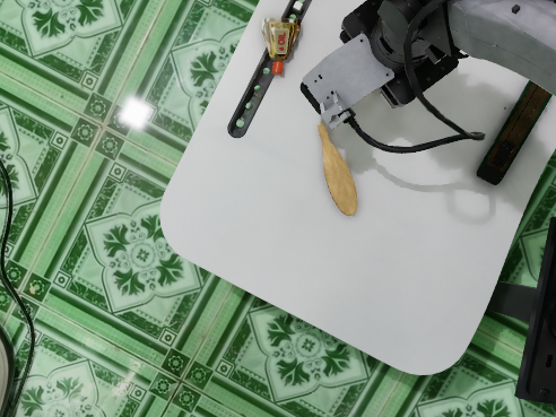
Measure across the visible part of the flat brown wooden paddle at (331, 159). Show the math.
Physical size ≈ 10.9 cm
Opposite edges: (318, 124), (352, 214)
Apparent size = √((352 − 318)² + (214 − 124)²) = 96 px
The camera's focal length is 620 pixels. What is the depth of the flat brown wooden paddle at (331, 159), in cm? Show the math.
Distance from the camera = focal length × physical size ÷ apparent size = 620 × 10.9 ÷ 96 = 70.4 cm
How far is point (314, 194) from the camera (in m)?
0.72
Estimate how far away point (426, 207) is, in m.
0.71
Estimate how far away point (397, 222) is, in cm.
71.2
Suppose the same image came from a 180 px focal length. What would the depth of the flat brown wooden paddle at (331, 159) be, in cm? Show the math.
Distance from the camera = focal length × physical size ÷ apparent size = 180 × 10.9 ÷ 96 = 20.4 cm
